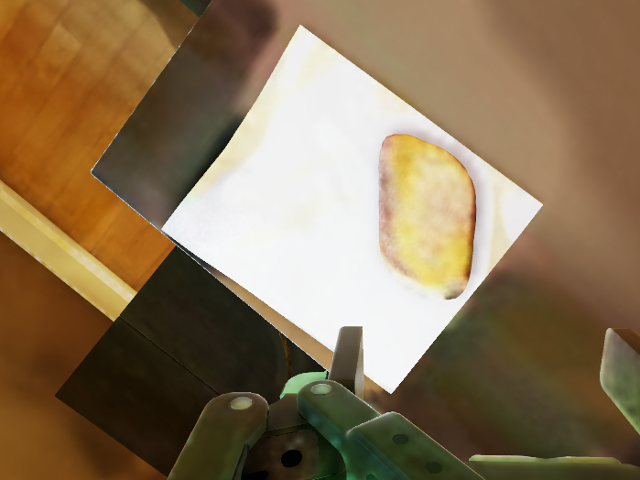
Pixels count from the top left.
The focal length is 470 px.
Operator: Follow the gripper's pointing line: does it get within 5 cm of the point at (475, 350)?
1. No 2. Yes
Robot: 1
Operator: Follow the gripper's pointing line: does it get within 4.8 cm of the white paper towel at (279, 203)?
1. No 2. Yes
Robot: 1
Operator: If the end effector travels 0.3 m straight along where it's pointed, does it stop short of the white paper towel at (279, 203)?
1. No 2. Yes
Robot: 1
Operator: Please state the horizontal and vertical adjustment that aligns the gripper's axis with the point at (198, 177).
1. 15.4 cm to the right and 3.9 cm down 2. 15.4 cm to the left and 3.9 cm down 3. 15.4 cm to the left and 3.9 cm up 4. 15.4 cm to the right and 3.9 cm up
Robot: 3
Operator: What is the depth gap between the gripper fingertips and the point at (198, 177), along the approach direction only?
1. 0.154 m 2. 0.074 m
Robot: 1
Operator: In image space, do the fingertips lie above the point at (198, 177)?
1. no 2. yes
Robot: 1
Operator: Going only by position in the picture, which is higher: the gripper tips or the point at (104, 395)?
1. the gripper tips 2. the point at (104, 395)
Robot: 1
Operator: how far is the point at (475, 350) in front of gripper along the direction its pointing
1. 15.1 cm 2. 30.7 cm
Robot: 1
